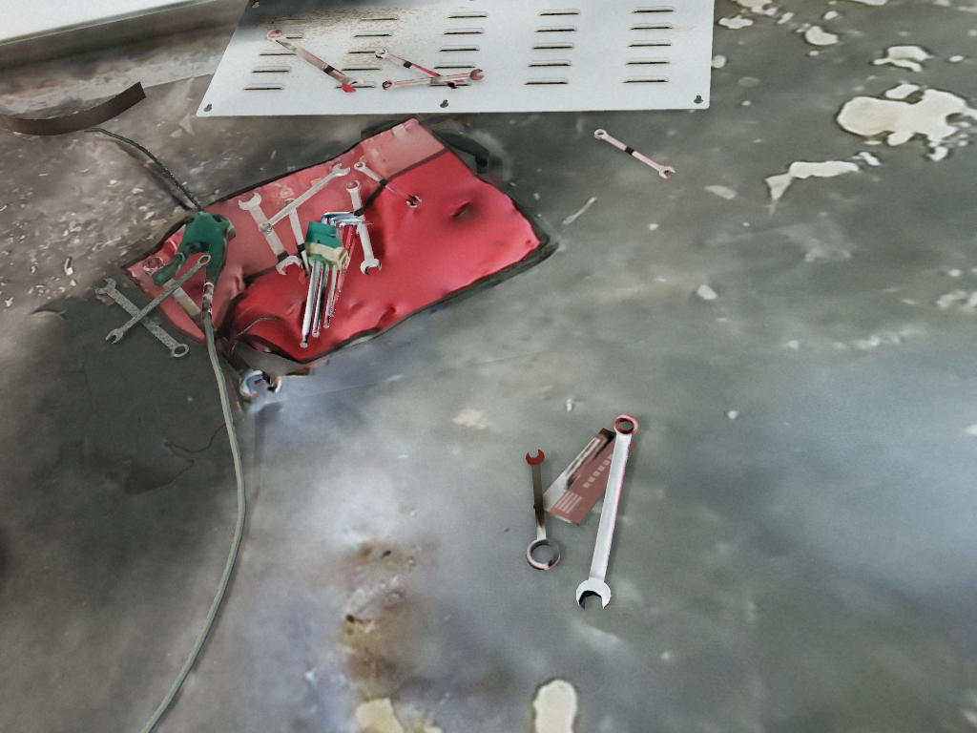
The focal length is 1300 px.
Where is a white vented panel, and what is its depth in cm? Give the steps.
Location: (594, 48)
Opposite edges: (222, 58), (711, 51)
Span in the image = √((711 − 222)² + (58 − 51)²) = 489 px
Real span ≈ 68.2 cm
Depth = focal length × real span ÷ span in the image = 1300 × 68.2 ÷ 489 = 181.3 cm
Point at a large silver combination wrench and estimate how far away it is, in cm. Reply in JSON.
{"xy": [616, 482], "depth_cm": 125.0}
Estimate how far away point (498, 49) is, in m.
1.77
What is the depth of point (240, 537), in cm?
126.8
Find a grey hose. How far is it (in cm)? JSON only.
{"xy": [226, 408], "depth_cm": 134.9}
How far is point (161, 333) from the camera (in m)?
1.48
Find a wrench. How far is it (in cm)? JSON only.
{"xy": [541, 538], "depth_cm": 122.1}
